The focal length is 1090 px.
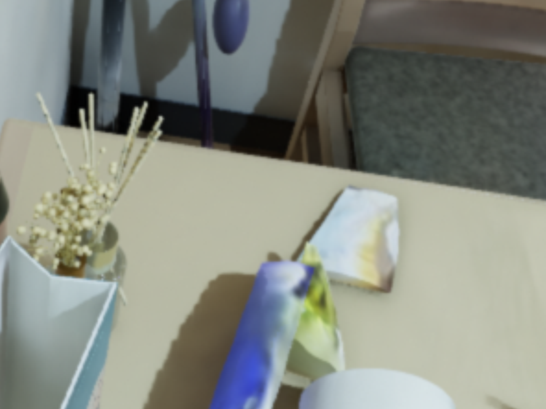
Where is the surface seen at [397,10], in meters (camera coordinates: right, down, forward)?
(0.181, -0.282, 1.564)

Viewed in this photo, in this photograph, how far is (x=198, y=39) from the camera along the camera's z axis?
5.131 ft

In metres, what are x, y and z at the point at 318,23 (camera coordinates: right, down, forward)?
(0.072, -0.288, 1.711)

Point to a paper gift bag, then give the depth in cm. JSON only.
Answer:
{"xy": [23, 391], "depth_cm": 69.7}

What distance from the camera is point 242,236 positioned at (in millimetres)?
922

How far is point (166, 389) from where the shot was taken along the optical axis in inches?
32.48

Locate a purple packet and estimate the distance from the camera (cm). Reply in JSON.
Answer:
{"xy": [235, 402], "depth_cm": 72.9}

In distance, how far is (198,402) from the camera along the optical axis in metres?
0.823

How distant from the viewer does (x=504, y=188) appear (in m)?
1.476

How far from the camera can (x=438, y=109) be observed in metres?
1.543

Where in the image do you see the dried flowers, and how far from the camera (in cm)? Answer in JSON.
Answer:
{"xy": [85, 199], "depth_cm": 63.0}

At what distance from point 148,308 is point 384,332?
193 mm

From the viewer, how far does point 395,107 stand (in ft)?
5.021

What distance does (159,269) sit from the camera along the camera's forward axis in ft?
2.912

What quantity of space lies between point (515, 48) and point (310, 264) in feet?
2.969

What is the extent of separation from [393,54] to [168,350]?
86.2 cm
